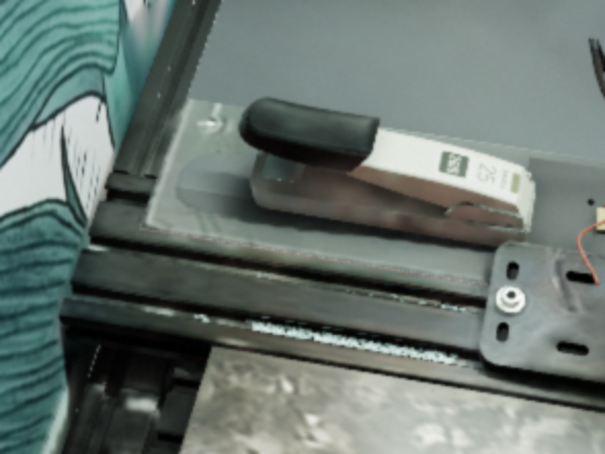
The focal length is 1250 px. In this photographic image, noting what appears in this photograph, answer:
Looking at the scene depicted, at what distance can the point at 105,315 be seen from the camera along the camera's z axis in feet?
2.136

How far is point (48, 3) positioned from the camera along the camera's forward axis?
1.865 ft

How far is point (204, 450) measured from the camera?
0.612 metres

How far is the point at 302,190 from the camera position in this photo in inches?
25.91

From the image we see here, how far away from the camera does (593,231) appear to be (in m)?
0.652

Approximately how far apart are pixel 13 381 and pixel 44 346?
3.7cm

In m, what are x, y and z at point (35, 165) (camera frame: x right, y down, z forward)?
(-0.122, -0.029, 0.586)

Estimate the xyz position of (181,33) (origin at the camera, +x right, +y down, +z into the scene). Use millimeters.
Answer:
(-72, -115, 750)

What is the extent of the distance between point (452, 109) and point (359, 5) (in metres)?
0.096

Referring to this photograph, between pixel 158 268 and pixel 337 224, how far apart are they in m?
0.096

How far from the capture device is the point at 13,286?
23.02 inches

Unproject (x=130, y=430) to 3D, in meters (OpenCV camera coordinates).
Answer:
(-0.089, 0.105, 0.668)

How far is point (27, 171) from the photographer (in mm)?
578

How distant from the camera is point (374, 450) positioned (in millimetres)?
605

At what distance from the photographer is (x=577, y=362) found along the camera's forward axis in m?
0.606
